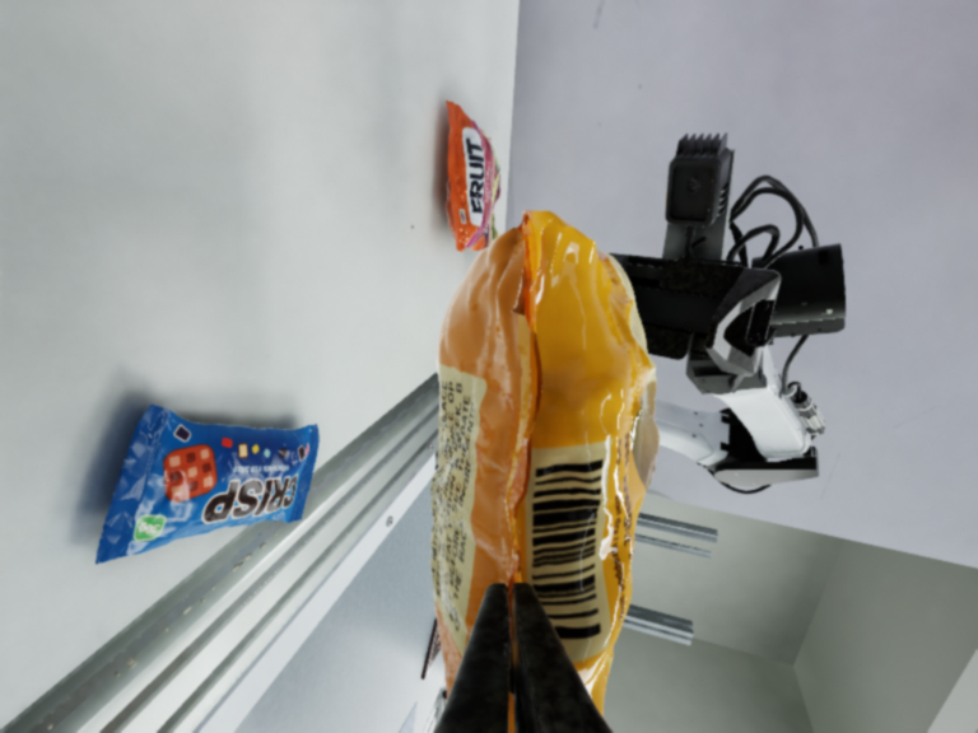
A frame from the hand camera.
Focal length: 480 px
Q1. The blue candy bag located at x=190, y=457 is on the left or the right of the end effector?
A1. left

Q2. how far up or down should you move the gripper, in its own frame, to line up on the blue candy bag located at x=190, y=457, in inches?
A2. down 1.8 inches

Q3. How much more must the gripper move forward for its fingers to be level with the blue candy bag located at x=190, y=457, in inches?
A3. roughly 4.8 inches

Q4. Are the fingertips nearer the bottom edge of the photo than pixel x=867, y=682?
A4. no

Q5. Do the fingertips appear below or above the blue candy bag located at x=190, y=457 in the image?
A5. below

